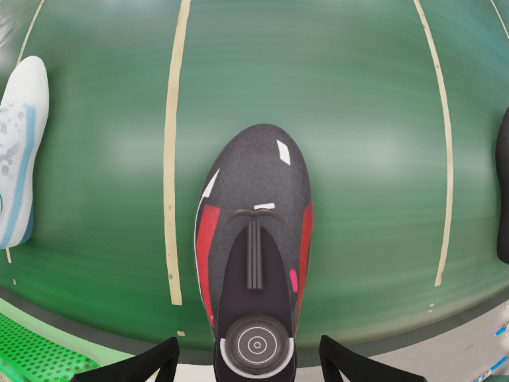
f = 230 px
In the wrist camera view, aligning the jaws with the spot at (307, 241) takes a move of 0.04m right and 0.06m up.
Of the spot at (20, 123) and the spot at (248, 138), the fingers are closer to the spot at (248, 138).
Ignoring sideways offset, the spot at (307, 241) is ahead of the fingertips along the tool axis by 0.04m.
